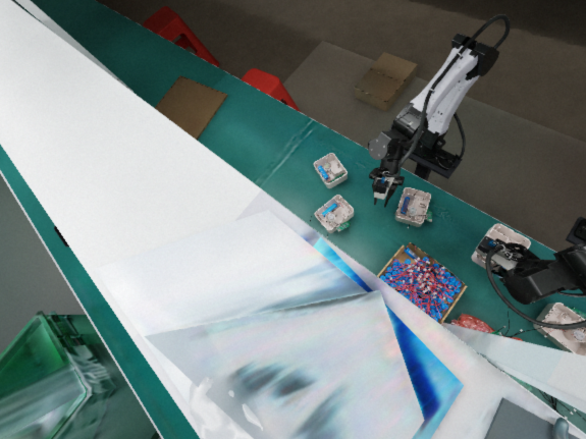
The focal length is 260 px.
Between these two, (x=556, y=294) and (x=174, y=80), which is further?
(x=174, y=80)

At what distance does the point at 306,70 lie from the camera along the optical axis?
7.504 ft

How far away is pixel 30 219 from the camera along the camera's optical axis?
4.968 ft

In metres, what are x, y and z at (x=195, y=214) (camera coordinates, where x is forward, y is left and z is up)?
(0.616, 0.216, 0.014)

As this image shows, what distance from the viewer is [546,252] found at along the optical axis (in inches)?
29.53

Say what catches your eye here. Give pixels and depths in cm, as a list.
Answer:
- white plastic housing [422,210]: 89.7 cm
- blue folder [437,391]: 37.4 cm
- carton [380,94]: 184.5 cm

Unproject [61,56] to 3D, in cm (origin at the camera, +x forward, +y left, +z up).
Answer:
(103.0, 83.8, 60.3)

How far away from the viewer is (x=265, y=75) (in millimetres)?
1711

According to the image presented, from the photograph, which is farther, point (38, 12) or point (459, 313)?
point (38, 12)

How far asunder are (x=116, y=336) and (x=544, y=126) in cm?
260.4

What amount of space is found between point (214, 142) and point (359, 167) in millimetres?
720

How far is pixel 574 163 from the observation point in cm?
140.2

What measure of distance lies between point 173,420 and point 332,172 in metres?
1.034

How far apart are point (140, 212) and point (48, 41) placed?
3.265 feet

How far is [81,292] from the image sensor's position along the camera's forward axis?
124.8cm

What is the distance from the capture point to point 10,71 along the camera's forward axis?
1.098 meters

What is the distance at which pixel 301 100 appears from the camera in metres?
2.196
